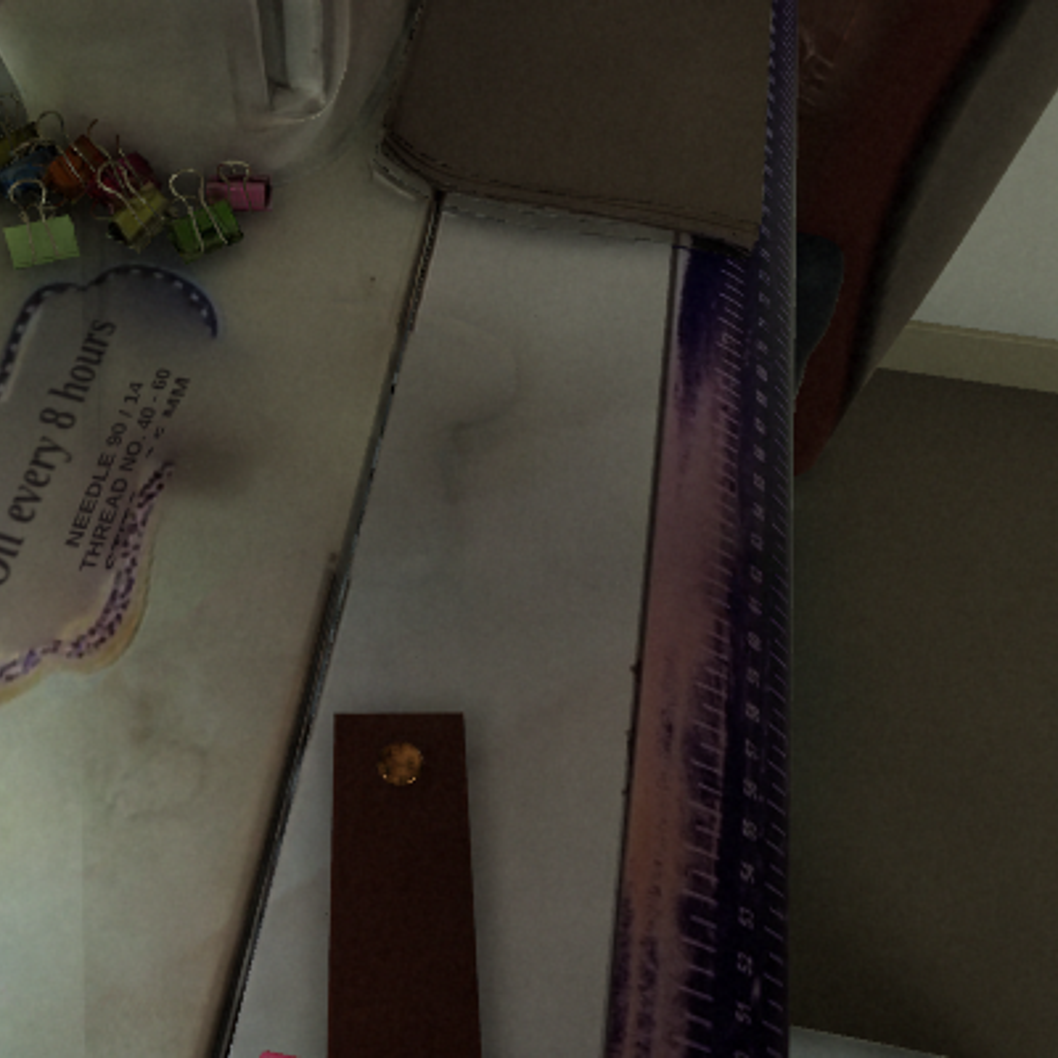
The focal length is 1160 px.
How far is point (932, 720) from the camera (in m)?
1.072
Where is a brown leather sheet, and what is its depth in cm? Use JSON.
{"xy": [599, 204], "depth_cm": 35.2}
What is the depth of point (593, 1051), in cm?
23.0
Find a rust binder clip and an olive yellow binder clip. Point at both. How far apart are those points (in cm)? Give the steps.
Rust binder clip: pixel (72, 183), depth ≈ 34.9 cm
Olive yellow binder clip: pixel (146, 204), depth ≈ 34.6 cm
Difference in the image plane ≈ 2.4 cm
Depth difference = 34.9 − 34.6 = 0.3 cm
Distance = √(difference in the image plane² + depth difference²) = √(2.4² + 0.3²) = 2.4 cm
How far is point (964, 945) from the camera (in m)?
0.963
